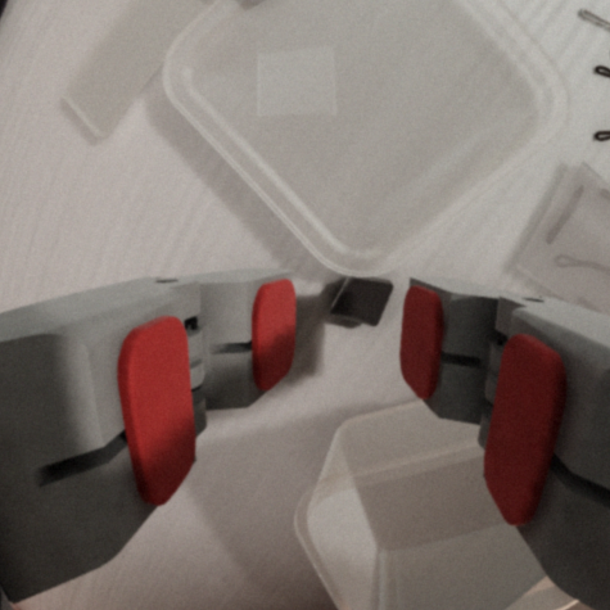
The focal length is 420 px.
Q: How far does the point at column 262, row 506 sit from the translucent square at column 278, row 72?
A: About 227 millimetres, straight-line.
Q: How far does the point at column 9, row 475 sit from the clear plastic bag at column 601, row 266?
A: About 221 millimetres, straight-line.
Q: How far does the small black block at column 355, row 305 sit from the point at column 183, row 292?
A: About 102 millimetres, straight-line.
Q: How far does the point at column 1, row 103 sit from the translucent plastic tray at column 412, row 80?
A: About 228 millimetres, straight-line.
